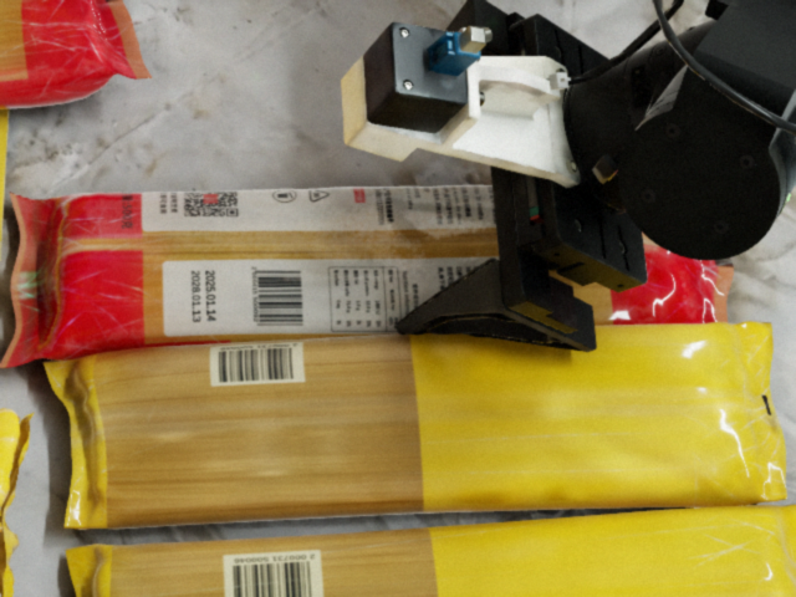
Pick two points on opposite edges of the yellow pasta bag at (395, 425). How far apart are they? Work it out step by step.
Actual span ≈ 28.8 cm
Edges: (71, 437), (775, 411)
Span in pixels = √((775 - 71)² + (437 - 411)²) = 704 px
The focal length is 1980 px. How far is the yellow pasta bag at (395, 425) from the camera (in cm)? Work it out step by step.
Depth = focal length · actual span / span in pixels = 1980 · 28.8 / 704 = 81.0 cm
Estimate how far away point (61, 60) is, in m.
0.88
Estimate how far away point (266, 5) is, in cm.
95.6
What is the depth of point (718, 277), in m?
0.86
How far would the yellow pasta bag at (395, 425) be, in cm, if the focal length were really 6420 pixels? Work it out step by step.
Depth = focal length · actual span / span in pixels = 6420 · 28.8 / 704 = 262.6 cm
